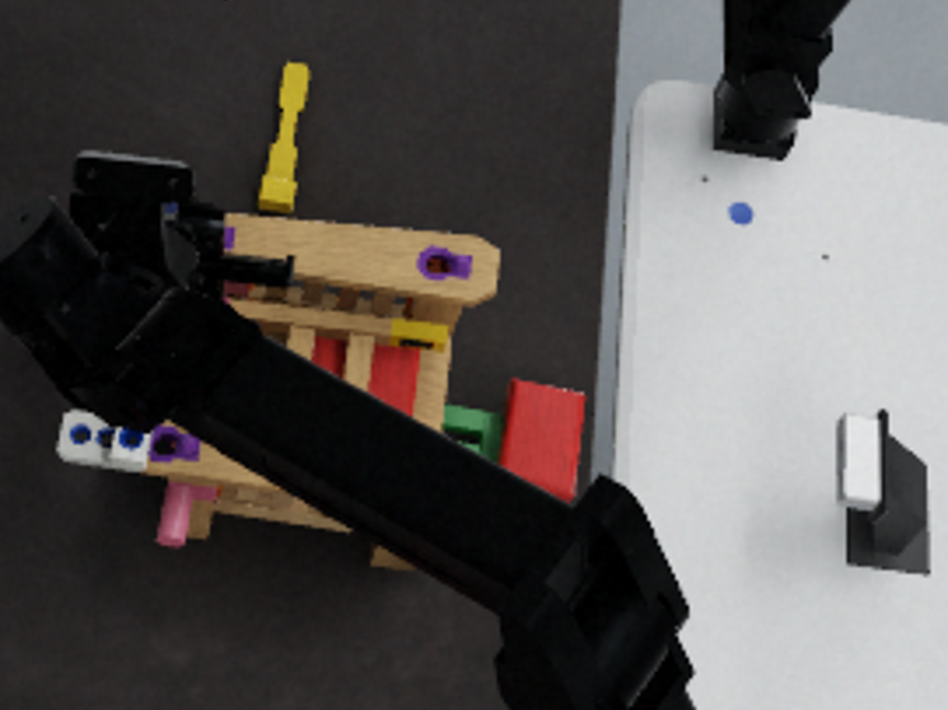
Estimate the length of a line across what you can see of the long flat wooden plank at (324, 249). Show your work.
True span ≈ 16.8 cm
Edges: (231, 236), (496, 274)
Span in pixels = sqrt((496 - 231)^2 + (274 - 236)^2) = 268 px
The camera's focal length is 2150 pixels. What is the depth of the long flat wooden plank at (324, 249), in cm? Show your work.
Distance = focal length * true span / span in pixels = 2150 * 16.8 / 268 = 134.8 cm
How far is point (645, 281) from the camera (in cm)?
151.5
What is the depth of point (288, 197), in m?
1.49
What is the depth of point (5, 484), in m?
1.39
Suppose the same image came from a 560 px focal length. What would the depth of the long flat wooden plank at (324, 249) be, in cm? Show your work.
Distance = focal length * true span / span in pixels = 560 * 16.8 / 268 = 35.1 cm
